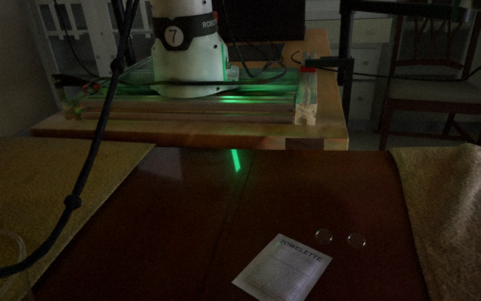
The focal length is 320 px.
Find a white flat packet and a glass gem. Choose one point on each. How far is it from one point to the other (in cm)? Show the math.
White flat packet: at (290, 270), depth ~ 30.2 cm
Glass gem: at (357, 244), depth ~ 32.0 cm
Difference in the image plane ~ 7.2 cm
Depth difference = 32.0 - 30.2 = 1.8 cm
Total distance = sqrt(difference in the image plane**2 + depth difference**2) = sqrt(7.2**2 + 1.8**2) = 7.4 cm
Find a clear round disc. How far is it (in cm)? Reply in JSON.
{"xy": [320, 237], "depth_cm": 33.1}
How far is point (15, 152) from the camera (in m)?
0.551
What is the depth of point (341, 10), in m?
0.826
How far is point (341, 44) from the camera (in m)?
0.865
